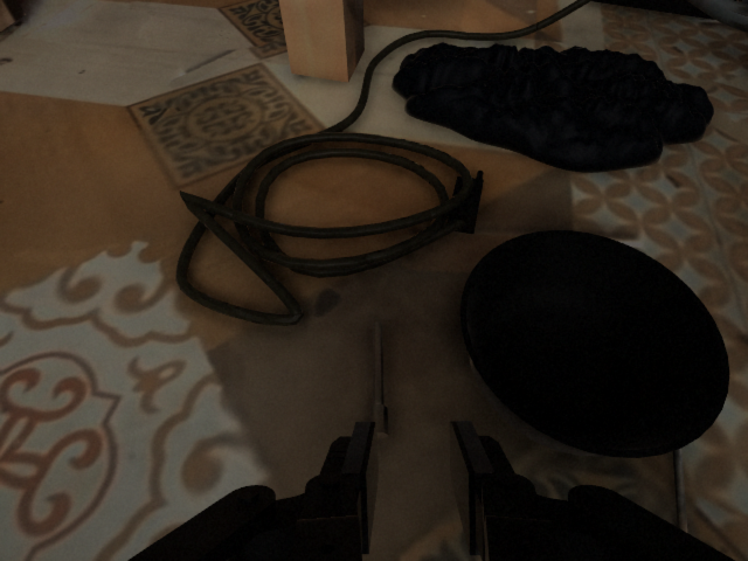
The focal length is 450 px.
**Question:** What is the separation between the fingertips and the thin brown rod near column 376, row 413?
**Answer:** 2.0 in.

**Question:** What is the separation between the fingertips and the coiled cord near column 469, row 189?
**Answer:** 6.6 in.

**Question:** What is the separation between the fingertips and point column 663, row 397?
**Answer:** 4.6 in.

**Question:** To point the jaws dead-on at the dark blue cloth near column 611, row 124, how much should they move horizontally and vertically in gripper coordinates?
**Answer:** Right: 5.2 in, then up: 5.8 in.

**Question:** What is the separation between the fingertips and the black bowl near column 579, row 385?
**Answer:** 4.0 in.

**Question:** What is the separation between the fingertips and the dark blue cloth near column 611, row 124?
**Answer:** 10.3 in.

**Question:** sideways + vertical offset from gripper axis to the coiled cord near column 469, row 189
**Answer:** Right: 1.4 in, then up: 3.9 in.

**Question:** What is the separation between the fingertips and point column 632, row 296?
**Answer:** 5.3 in.

